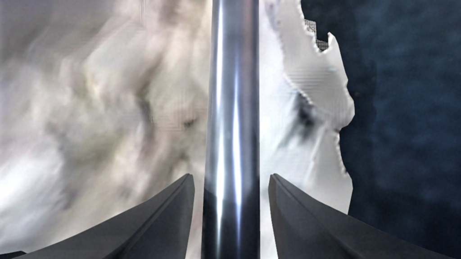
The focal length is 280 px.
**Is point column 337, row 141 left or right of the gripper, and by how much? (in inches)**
right: 2.4

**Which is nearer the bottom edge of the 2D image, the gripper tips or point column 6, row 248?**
point column 6, row 248

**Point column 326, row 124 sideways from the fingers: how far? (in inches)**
right: 2.2

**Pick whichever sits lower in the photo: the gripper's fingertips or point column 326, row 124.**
the gripper's fingertips

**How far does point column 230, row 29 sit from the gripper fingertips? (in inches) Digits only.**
2.4

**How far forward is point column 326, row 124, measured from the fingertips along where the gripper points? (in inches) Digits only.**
1.9

